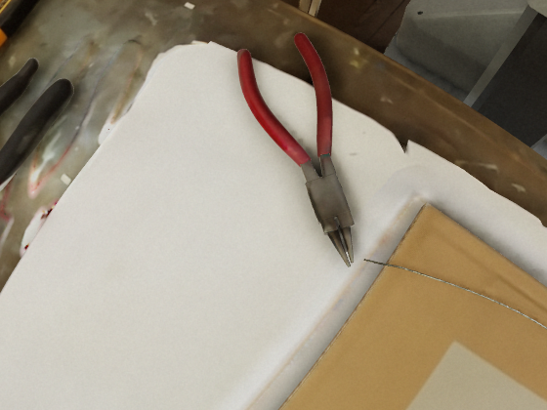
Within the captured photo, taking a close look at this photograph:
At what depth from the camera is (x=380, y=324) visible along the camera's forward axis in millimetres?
187

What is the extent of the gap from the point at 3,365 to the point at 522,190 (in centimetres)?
30.6

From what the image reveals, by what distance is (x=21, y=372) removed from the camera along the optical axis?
0.195 meters

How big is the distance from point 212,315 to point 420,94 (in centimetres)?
16.5

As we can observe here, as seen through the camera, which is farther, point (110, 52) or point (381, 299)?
point (110, 52)

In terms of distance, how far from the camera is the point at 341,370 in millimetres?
182

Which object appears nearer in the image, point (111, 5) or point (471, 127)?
point (471, 127)

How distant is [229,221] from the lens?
0.701 feet

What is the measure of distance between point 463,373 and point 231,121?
17.6 cm

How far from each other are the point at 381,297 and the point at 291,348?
0.049 meters

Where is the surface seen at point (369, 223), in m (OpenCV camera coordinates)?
(0.048, 0.009, 0.208)

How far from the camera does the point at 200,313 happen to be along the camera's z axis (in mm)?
203

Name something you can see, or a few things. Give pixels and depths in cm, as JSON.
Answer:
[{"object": "red handled needle nose pliers", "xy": [327, 196], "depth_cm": 20.5}]

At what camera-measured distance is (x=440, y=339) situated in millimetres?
183

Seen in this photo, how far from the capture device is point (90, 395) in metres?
0.194

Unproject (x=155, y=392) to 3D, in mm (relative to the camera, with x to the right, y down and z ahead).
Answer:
(-58, 96, 194)

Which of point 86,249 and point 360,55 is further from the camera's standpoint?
point 360,55

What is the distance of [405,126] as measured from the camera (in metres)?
0.222
